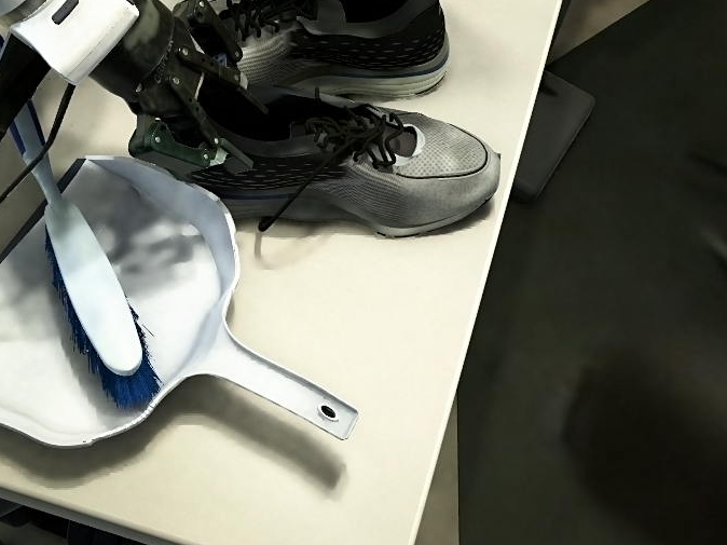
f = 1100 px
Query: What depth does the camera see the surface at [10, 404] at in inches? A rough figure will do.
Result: About 34 inches.
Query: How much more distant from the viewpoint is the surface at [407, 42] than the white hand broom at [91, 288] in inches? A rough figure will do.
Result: Looks like 5 inches.
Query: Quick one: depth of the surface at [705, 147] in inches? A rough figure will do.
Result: Roughly 81 inches.
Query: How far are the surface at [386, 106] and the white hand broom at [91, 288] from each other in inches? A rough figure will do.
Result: Estimated: 13 inches.
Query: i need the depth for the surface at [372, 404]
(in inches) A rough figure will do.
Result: About 35 inches from the camera.
